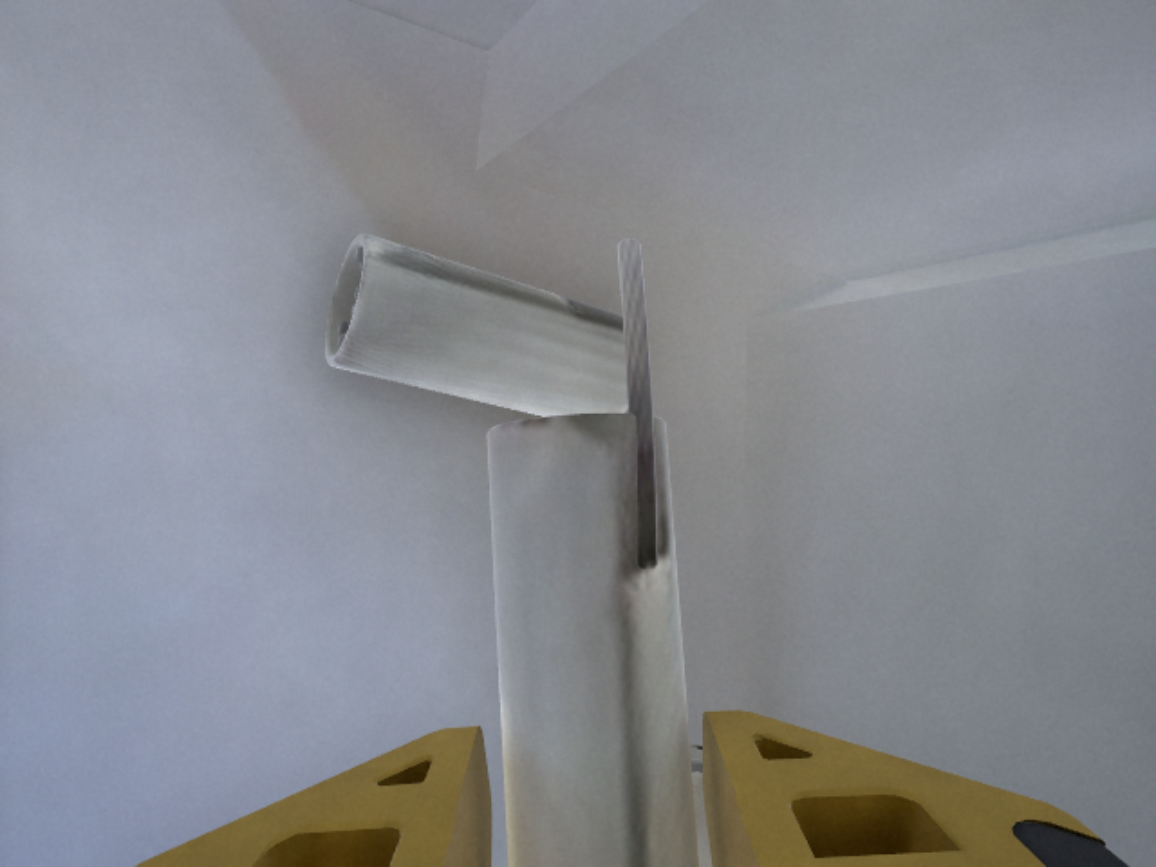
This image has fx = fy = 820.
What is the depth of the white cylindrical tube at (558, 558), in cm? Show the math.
Real size ≈ 1.9 cm
Edges: (493, 562), (675, 551)
Size in pixels = √((675 − 493)² + (562 − 551)²) = 182 px
Depth = focal length × real size / size in pixels = 820 × 1.9 / 182 = 8.6 cm
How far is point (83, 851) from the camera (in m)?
0.114
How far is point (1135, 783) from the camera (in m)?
0.110
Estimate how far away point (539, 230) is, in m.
0.150
